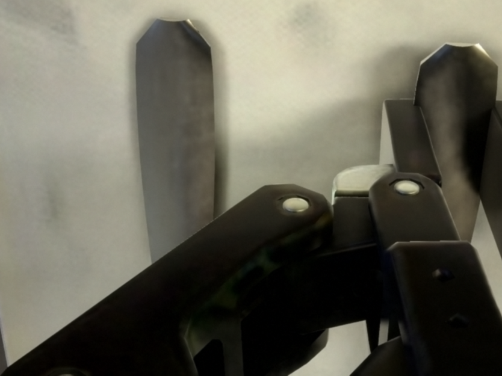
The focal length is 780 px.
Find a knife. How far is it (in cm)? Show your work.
Location: (184, 74)
Edges: (138, 141), (214, 138)
Span in the image = sqrt((214 - 138)^2 + (141 - 138)^2) = 76 px
True span: about 1.7 cm
Depth = focal length * true span / span in the image = 780 * 1.7 / 76 = 17.4 cm
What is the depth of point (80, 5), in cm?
16.7
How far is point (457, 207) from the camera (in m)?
0.174
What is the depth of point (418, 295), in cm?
9.5
